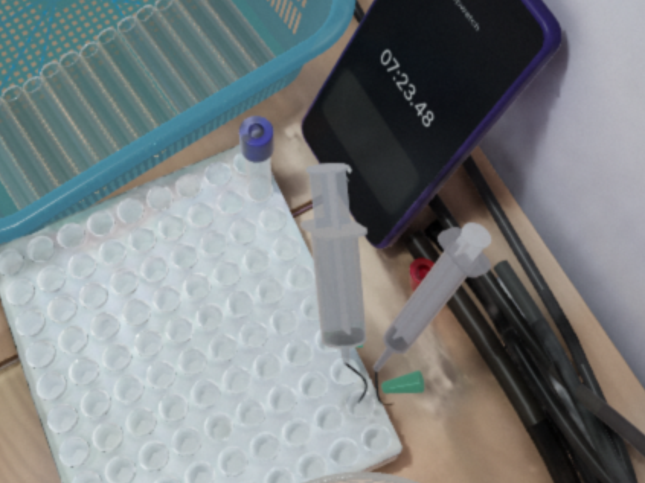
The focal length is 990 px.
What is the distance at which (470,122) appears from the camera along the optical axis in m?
0.416

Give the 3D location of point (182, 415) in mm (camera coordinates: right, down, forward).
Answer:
(-66, 82, 464)

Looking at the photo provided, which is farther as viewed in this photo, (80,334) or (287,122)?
(287,122)

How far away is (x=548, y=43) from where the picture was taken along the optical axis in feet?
1.233

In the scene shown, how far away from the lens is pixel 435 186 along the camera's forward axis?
17.51 inches

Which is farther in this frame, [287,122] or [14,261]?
[287,122]

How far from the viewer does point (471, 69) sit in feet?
1.338

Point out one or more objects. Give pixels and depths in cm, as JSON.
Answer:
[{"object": "small syringe", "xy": [465, 241], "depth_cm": 35.5}, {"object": "glass test tube", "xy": [43, 104], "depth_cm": 51.1}, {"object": "black phone", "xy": [415, 122], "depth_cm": 44.2}]

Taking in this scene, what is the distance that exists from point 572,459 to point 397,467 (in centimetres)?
8.0

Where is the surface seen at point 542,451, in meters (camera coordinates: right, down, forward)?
(0.101, 0.097, 0.460)

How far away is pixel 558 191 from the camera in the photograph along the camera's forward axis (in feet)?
1.518

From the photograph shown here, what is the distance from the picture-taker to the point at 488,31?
39.6 centimetres

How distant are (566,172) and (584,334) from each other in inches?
3.52

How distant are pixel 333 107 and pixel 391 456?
0.553ft

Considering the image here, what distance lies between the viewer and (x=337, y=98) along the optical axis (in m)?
0.479

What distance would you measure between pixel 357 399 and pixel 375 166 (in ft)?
0.362

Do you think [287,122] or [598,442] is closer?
[598,442]

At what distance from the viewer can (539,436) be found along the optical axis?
46.0 centimetres
